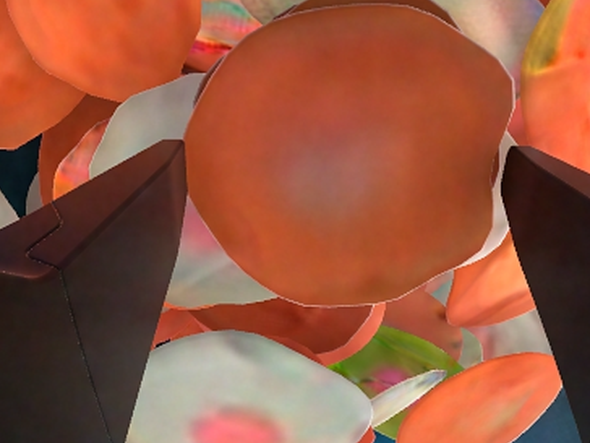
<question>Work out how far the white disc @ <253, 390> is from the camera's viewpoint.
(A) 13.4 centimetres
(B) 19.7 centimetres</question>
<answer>A</answer>
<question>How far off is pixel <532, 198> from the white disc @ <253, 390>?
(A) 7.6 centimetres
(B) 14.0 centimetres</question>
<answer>A</answer>
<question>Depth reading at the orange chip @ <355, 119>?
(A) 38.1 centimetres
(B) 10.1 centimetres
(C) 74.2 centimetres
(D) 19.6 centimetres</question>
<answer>B</answer>
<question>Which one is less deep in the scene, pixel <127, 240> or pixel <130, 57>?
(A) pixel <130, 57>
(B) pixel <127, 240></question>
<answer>B</answer>
